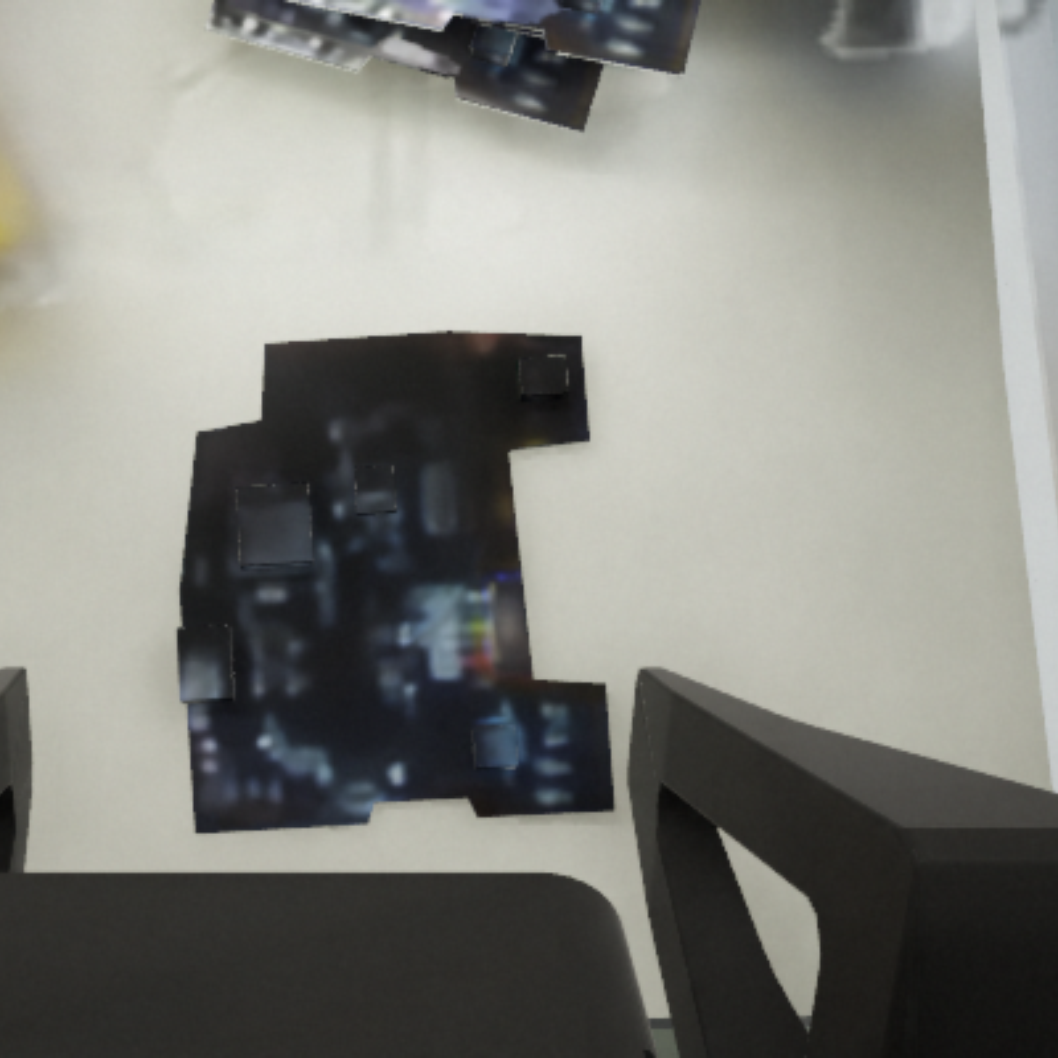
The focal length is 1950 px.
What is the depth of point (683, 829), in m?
0.194
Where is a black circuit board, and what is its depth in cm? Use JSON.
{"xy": [408, 535], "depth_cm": 23.9}
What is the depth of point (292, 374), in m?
0.244
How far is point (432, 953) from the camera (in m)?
0.119
